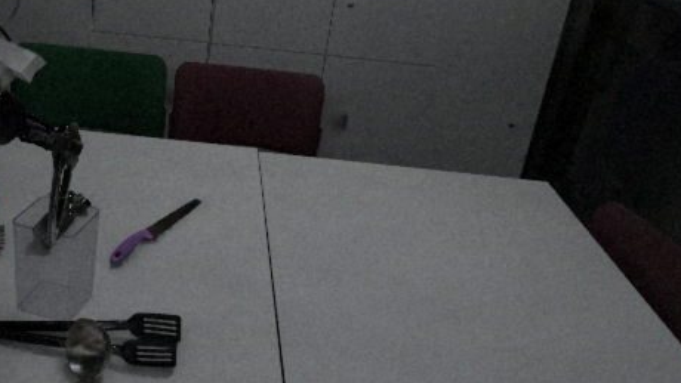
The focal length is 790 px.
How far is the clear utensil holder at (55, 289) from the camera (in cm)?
128.1
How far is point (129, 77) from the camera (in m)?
2.450
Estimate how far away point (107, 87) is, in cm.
246.9
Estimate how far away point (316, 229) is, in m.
1.654
